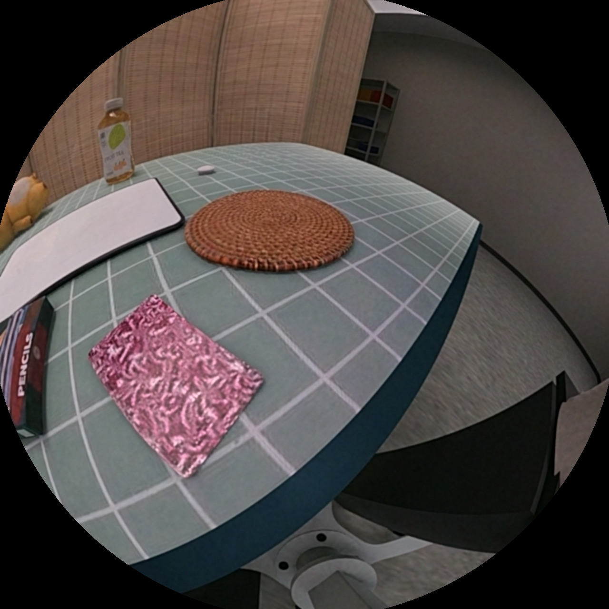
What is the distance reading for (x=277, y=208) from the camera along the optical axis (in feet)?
0.625

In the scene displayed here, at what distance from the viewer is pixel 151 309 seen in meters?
0.100

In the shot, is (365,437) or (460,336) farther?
(460,336)

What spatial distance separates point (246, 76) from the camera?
551 millimetres

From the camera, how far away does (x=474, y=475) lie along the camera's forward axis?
0.120 meters

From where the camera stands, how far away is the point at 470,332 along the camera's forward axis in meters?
1.149

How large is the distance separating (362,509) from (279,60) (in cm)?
149.4

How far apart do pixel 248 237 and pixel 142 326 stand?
9.5 centimetres

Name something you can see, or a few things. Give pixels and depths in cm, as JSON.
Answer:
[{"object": "drink bottle", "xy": [117, 171], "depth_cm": 24.8}, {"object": "whiteboard", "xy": [154, 210], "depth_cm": 17.0}, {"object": "brown woven round placemat", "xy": [234, 236], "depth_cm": 15.0}]

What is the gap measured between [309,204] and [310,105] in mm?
815

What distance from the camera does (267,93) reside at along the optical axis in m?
0.609

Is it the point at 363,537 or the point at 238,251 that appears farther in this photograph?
the point at 363,537

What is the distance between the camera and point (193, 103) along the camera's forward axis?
58.0cm

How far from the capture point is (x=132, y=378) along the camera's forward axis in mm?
74

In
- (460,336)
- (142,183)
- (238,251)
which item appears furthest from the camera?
(460,336)

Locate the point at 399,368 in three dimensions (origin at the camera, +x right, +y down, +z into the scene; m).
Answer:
(0.050, 0.033, 0.102)

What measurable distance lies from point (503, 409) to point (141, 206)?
1.637 metres

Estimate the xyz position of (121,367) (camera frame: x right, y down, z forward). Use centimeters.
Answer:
(-8.8, 3.0, 7.5)
